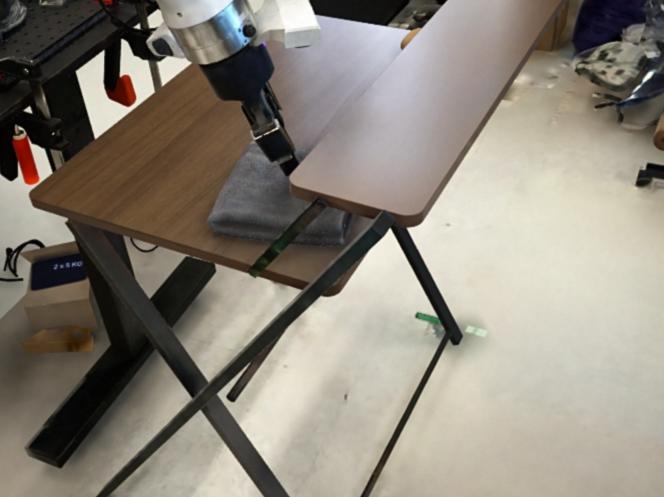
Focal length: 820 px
Say the depth of the spot at column 508, row 265.
=> around 6.4 feet
hey which is further back, the spot at column 384, row 64 or the spot at column 129, row 320
=> the spot at column 129, row 320
Looking at this photo, what's the depth of the spot at column 604, row 207?
=> around 6.9 feet
please estimate depth for the spot at column 39, row 69
=> around 3.7 feet
